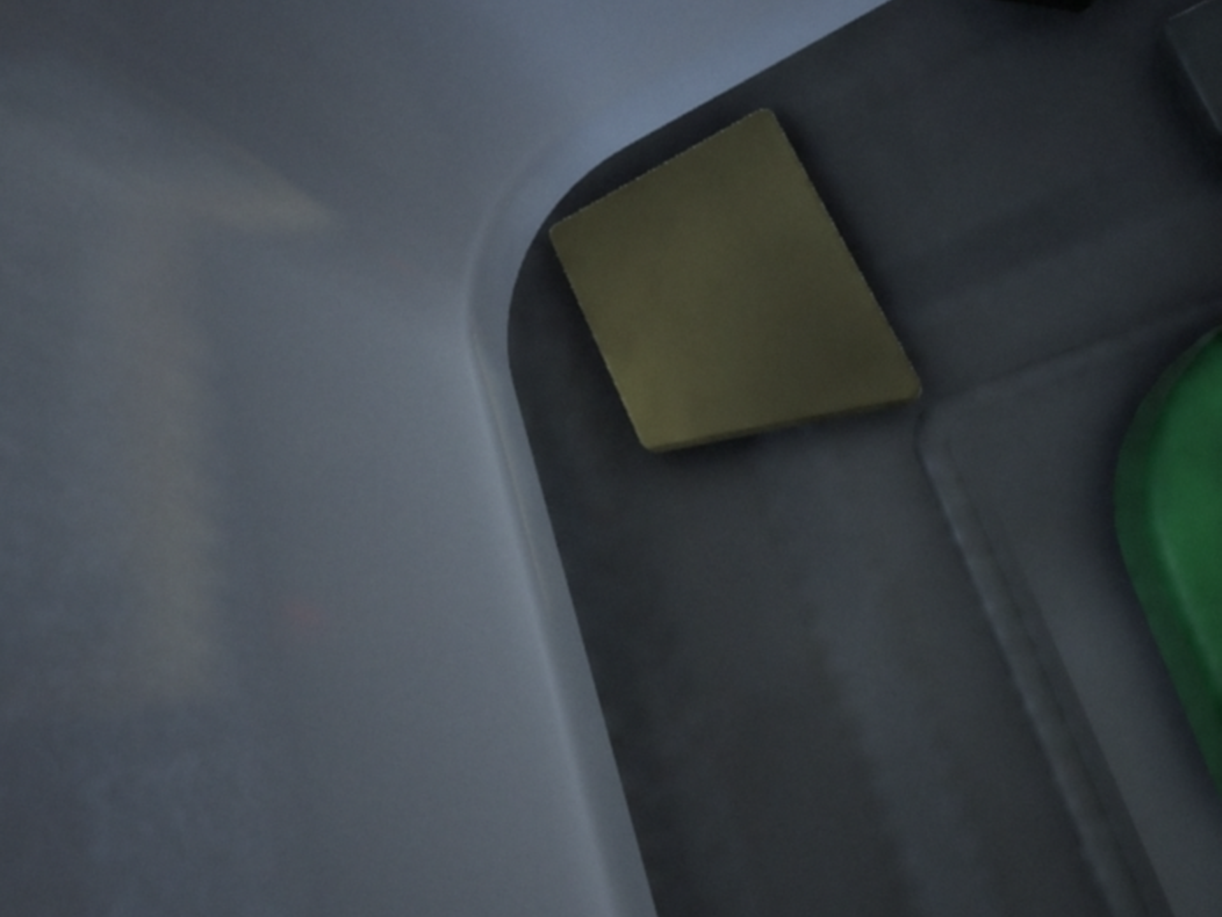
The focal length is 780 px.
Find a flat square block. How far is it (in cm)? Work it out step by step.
Pixel: (710, 341)
Opposite edges: (612, 379), (847, 250)
Size in pixels = √((847 - 612)² + (379 - 250)²) = 268 px
Real size ≈ 3.1 cm
Depth = focal length · real size / size in pixels = 780 · 3.1 / 268 = 9.0 cm
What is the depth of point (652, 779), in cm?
9.5
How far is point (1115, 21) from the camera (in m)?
0.087
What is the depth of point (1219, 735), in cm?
6.1
